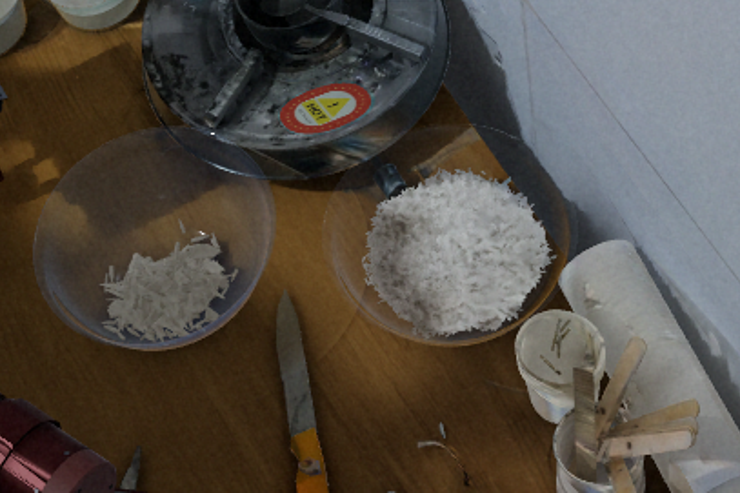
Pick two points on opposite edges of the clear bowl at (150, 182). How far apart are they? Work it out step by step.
True size ~ 18.6 cm
Opposite edges: (93, 340), (216, 134)
Size in pixels = sqrt((216 - 93)**2 + (340 - 134)**2) = 240 px
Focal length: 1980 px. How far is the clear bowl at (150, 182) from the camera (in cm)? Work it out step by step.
Distance from the camera = focal length * true size / size in pixels = 1980 * 18.6 / 240 = 153.4 cm
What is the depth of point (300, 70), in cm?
159.7
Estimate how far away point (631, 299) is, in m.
1.47
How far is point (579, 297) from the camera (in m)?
1.50
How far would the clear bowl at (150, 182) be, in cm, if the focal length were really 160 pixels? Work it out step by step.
Distance from the camera = focal length * true size / size in pixels = 160 * 18.6 / 240 = 12.4 cm
